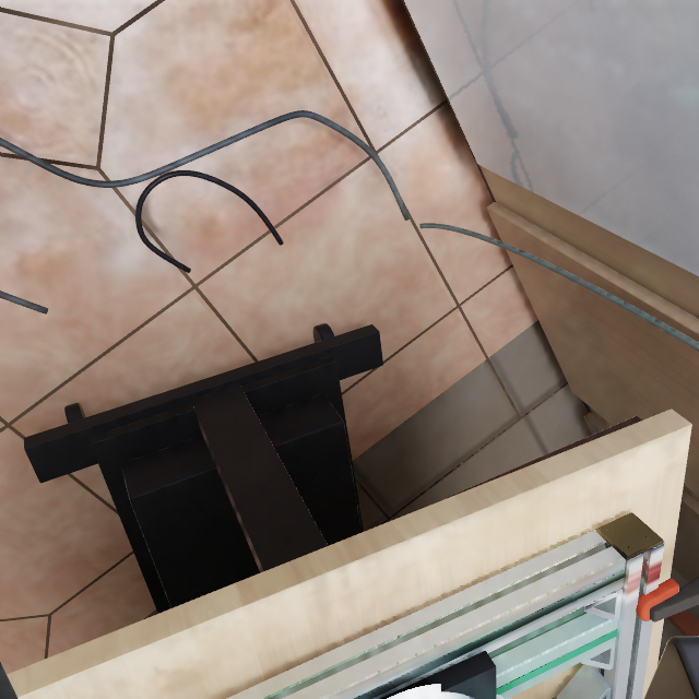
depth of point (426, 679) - 56 centimetres
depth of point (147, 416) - 115 centimetres
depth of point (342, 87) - 114 centimetres
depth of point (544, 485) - 58 centimetres
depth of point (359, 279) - 132 centimetres
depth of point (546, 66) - 80 centimetres
